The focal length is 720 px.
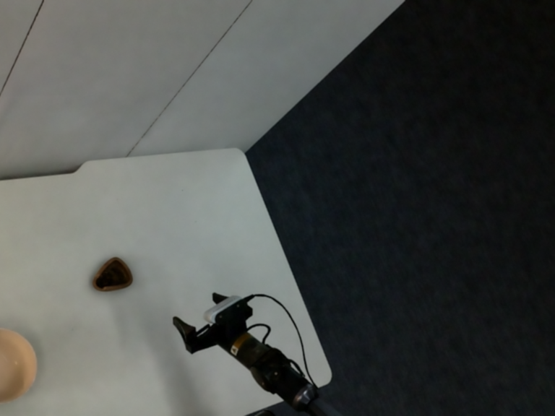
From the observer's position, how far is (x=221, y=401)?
5.480ft

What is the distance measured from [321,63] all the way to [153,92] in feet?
1.408

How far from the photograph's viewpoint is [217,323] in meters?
1.368

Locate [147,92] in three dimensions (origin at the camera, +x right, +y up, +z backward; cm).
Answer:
(-28.2, 25.0, -155.0)

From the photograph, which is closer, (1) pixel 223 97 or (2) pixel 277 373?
(2) pixel 277 373

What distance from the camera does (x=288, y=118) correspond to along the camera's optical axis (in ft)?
10.996

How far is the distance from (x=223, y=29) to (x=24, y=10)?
0.415 meters

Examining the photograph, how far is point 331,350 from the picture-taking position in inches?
113.97

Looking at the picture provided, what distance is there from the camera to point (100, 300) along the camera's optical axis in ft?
5.284

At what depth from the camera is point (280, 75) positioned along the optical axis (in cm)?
171.6

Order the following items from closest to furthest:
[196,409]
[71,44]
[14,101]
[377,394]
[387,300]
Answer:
[71,44] → [14,101] → [196,409] → [377,394] → [387,300]

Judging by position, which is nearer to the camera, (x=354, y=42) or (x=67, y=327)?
(x=67, y=327)

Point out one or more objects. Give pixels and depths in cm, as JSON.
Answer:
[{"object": "brown bowl", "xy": [124, 284], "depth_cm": 163.0}]

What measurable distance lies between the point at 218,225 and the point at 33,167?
49.2cm

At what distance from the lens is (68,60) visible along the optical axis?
4.335 feet

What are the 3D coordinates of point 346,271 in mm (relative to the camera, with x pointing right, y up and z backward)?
(299, -278, -3130)

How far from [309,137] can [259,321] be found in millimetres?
1677

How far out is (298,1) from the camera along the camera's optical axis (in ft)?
4.717
